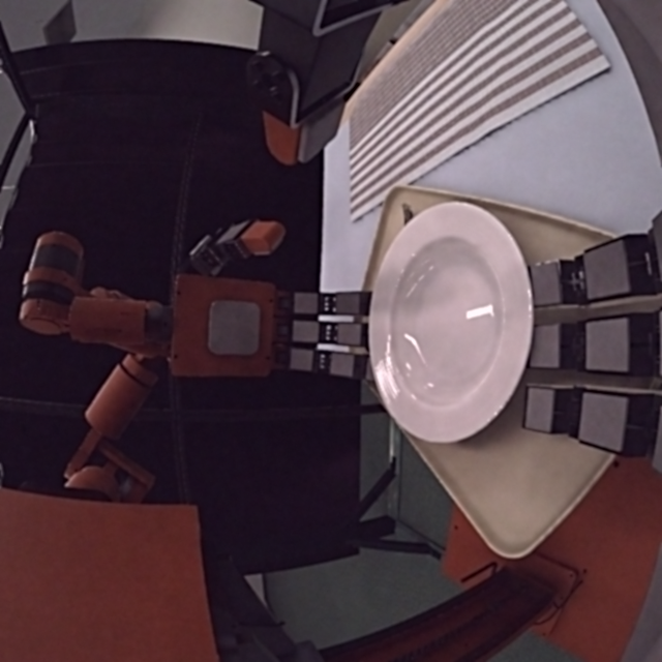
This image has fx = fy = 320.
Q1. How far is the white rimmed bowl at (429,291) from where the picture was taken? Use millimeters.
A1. Looks like 320 mm.

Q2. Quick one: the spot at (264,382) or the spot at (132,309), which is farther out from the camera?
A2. It would be the spot at (264,382).

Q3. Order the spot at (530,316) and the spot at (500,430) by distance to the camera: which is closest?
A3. That's the spot at (530,316).

